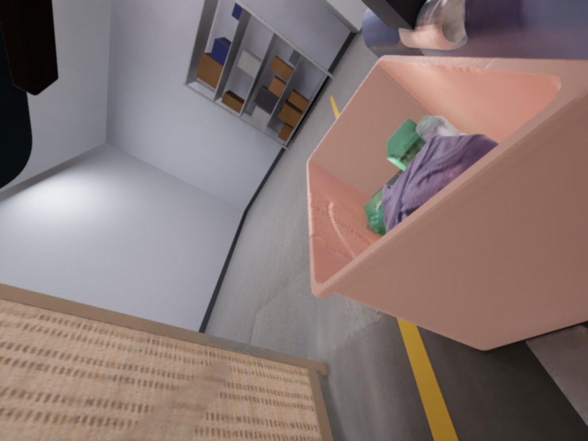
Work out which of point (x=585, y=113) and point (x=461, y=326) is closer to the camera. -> point (x=585, y=113)
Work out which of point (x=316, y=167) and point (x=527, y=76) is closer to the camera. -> point (x=527, y=76)
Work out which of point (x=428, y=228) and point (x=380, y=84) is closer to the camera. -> point (x=428, y=228)
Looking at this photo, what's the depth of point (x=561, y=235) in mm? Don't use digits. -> two hundred three millimetres
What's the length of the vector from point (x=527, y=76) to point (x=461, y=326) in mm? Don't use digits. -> three hundred twenty-eight millimetres
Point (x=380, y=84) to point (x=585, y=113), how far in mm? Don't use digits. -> four hundred thirty-five millimetres
